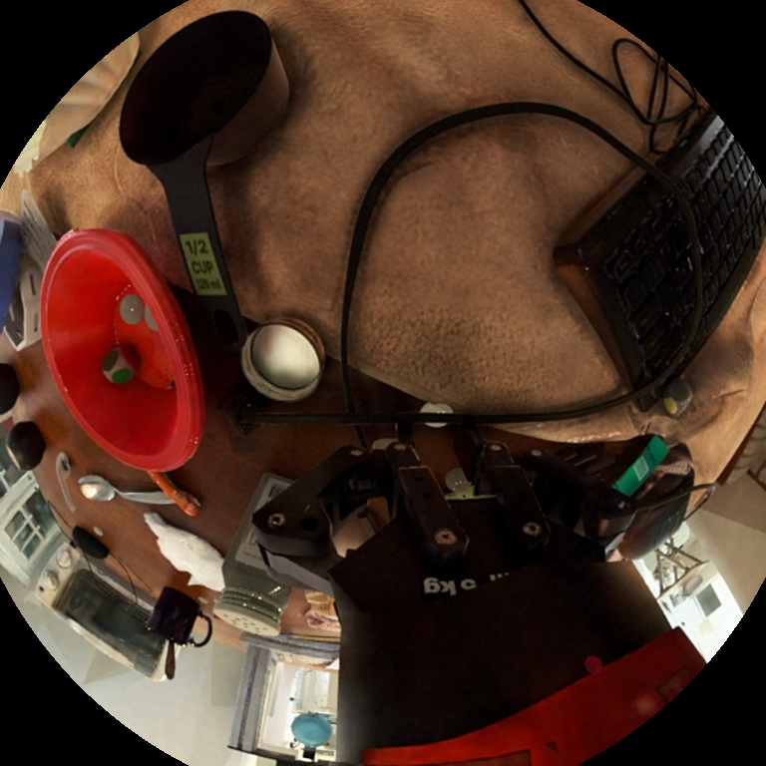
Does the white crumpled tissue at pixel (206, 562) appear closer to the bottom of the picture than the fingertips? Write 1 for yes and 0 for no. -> 1
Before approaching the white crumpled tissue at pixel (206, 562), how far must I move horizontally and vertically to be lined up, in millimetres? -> 216 mm to the left; 176 mm down
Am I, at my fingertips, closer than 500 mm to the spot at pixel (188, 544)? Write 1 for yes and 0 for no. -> 1
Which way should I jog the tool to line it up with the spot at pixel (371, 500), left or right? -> left
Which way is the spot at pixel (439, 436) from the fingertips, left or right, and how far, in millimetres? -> 6 mm to the right
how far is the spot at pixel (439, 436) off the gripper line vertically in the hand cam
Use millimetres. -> 6 mm down
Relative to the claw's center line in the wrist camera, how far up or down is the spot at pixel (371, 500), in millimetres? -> 63 mm down
